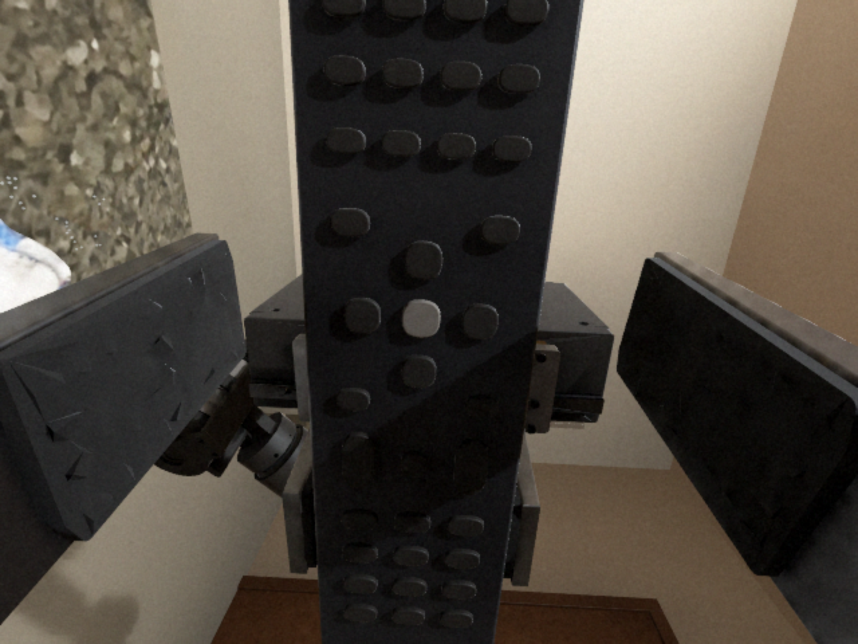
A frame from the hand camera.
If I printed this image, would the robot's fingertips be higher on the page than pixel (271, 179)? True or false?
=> False.
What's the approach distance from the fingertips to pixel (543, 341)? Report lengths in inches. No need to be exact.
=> Approximately 3in.
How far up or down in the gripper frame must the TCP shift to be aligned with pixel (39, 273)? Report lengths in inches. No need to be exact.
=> The gripper's vertical error to pixel (39, 273), expressed in its own frame, is 1in down.
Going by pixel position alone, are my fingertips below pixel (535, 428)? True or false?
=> False.
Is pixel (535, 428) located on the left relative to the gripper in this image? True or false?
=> false
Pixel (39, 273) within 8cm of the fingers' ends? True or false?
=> false
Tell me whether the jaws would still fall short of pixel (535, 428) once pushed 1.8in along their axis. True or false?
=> true
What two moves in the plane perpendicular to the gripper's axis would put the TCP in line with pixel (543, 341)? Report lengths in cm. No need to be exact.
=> Move the gripper 4cm to the right and 5cm down.
